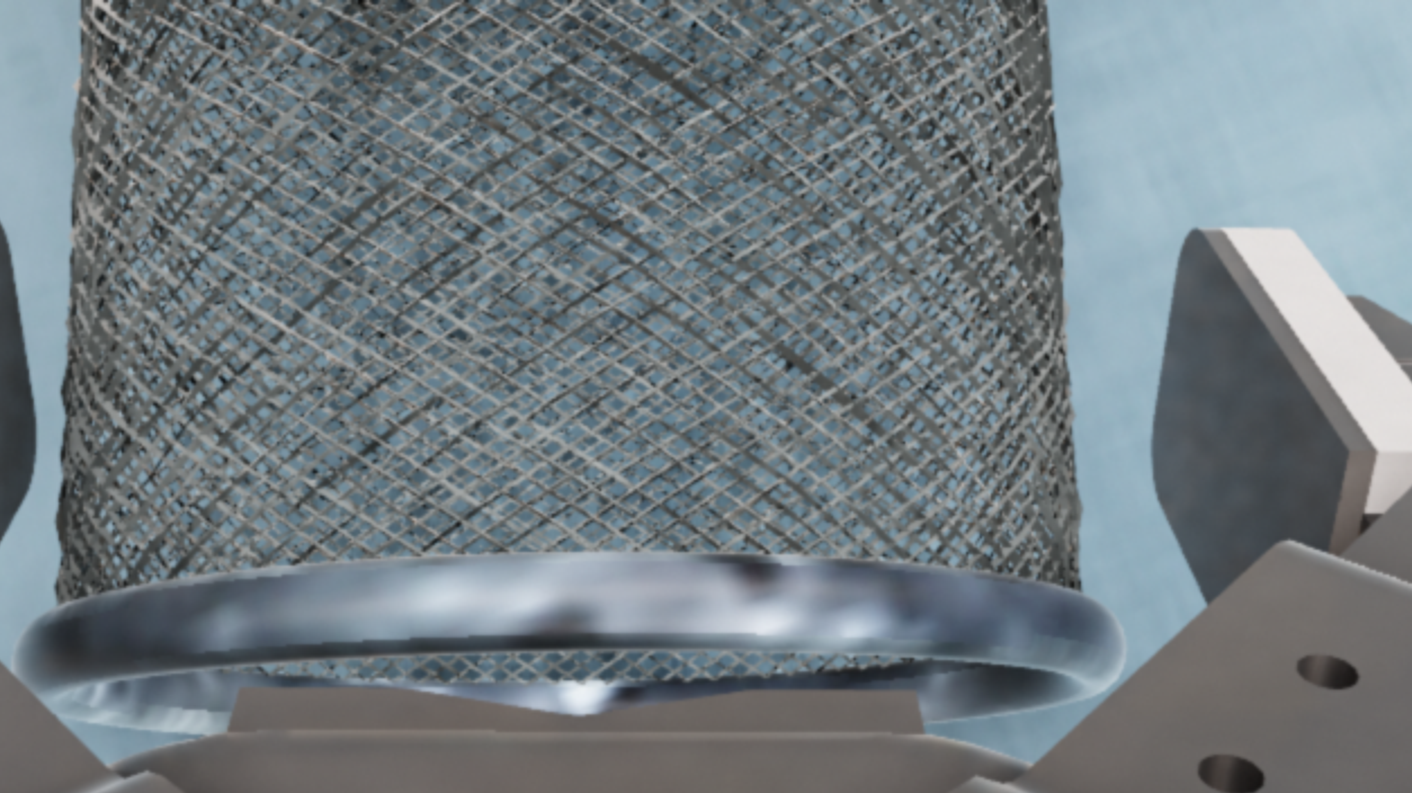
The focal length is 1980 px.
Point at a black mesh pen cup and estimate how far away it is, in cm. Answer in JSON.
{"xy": [973, 634], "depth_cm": 12.2}
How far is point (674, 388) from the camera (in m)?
0.20
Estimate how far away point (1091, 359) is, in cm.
20.3
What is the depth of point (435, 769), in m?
0.08
